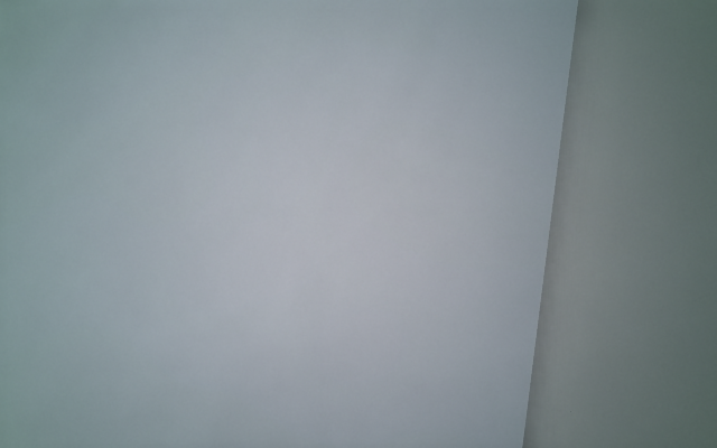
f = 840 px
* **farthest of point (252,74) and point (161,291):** Point (252,74)
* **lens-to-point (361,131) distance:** 9 inches
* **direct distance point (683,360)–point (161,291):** 5 inches
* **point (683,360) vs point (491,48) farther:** Point (491,48)
